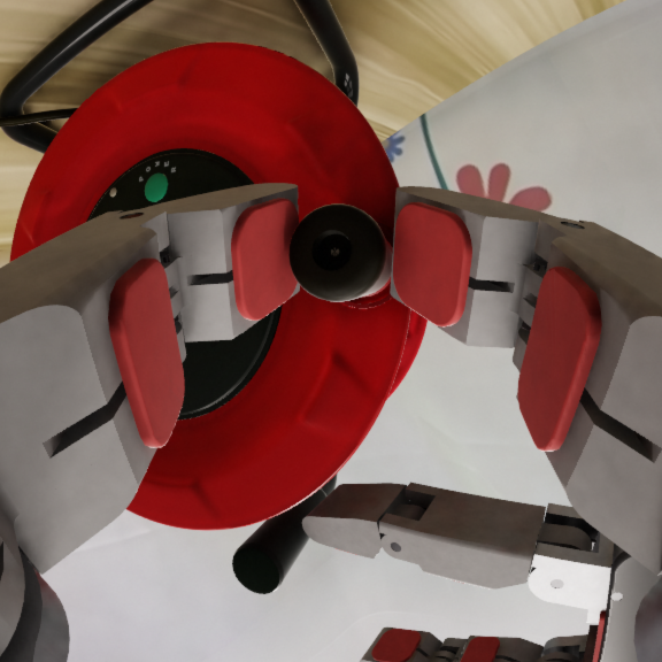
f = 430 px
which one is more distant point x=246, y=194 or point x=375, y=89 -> Point x=375, y=89 is deeper.
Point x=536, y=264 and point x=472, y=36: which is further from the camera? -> Farther: point x=472, y=36
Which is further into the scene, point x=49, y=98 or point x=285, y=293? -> Point x=49, y=98, by depth.
